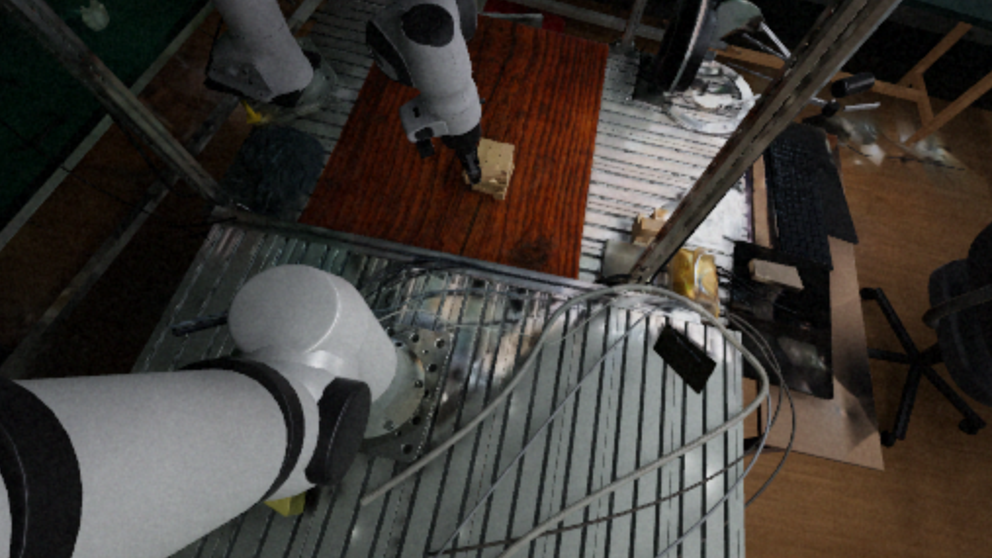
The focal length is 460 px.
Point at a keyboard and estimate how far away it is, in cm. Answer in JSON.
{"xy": [787, 159], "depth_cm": 124.4}
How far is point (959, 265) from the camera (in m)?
1.494
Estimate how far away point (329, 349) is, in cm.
45.3
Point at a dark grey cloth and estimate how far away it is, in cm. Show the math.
Position in the image: (270, 165)
Opposite edges: (238, 151), (312, 188)
Apparent span = sqrt((312 - 238)**2 + (188 - 151)**2) = 83 px
Real span ~ 17.8 cm
Depth = focal length * real span / apparent span = 460 * 17.8 / 83 = 98.7 cm
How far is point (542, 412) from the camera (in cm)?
81.0
